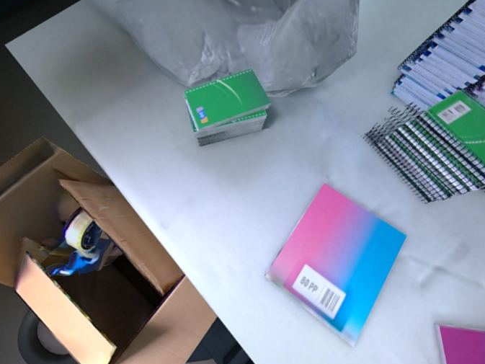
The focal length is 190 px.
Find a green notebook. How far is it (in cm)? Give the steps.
Location: (243, 92)
Opposite edges: (191, 110), (261, 85)
Span in pixels = sqrt((261 - 191)**2 + (110 - 85)**2) = 74 px
Physical span ~ 13.0 cm
Depth = focal length * physical span / span in pixels = 190 * 13.0 / 74 = 33.4 cm
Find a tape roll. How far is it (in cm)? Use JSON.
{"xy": [75, 228], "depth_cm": 34.6}
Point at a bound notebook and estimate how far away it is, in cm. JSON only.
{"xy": [463, 120], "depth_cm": 27.3}
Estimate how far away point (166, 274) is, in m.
0.336
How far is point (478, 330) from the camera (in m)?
0.272
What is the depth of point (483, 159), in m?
0.254
